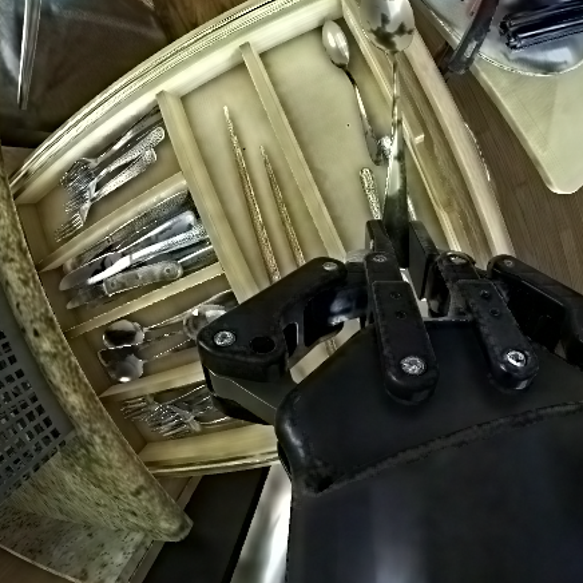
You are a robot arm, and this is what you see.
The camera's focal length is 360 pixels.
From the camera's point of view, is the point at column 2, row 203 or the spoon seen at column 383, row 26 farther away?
the point at column 2, row 203
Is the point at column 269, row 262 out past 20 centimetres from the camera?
yes
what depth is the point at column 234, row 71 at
roughly 30.7 centimetres
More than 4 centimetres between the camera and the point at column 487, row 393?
yes
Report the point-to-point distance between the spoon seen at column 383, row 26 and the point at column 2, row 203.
roughly 40.3 centimetres
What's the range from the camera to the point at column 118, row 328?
roughly 41.1 centimetres
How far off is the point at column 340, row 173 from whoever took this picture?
roughly 31.5 centimetres
